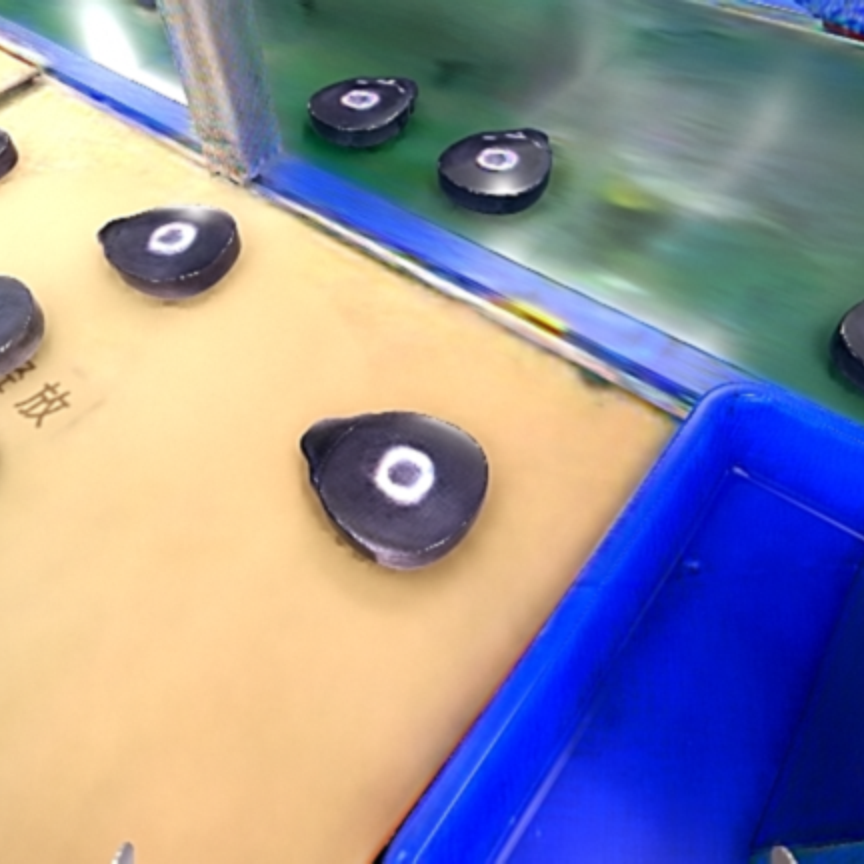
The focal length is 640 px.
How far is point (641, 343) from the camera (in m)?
0.323
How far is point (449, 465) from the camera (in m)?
0.273
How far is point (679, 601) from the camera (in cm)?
25.2
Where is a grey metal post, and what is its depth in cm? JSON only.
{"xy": [203, 47], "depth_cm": 34.9}
